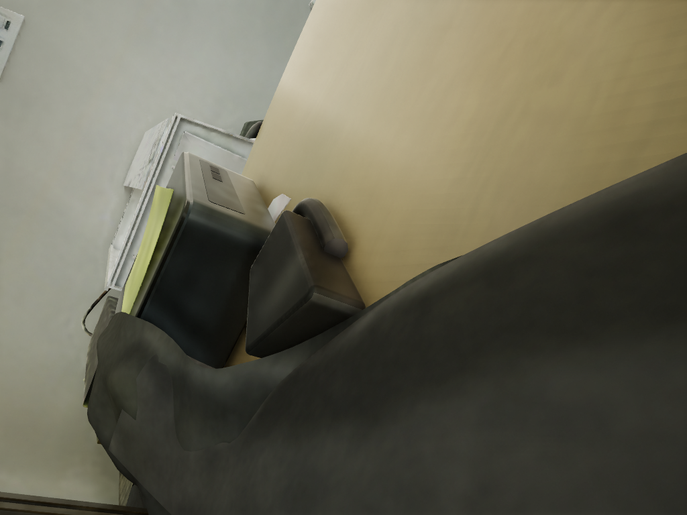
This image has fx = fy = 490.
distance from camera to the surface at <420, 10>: 193 mm
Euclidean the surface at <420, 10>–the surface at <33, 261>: 1310 mm
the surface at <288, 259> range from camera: 164 mm
